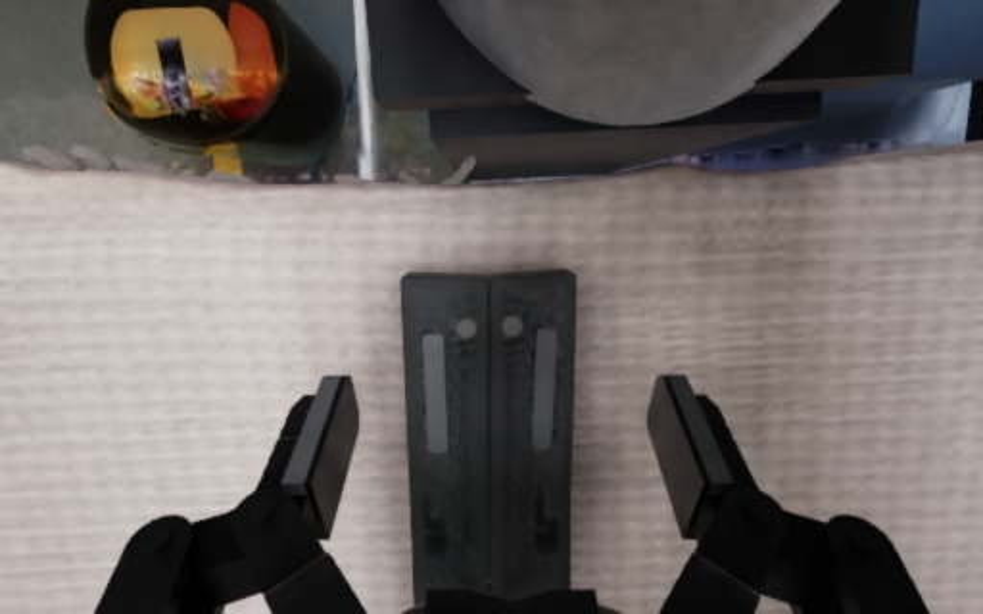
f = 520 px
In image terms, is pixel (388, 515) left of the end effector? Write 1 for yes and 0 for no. 1
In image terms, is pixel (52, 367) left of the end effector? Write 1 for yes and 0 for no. 1
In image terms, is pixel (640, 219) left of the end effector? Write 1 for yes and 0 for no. 0
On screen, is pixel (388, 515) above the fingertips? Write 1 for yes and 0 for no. 0
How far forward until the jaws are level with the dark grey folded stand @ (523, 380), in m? approx. 0.022 m
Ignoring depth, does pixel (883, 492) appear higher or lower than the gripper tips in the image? lower
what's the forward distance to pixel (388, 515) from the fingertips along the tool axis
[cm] approx. 1.0 cm
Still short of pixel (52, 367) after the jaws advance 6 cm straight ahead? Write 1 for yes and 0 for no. 0
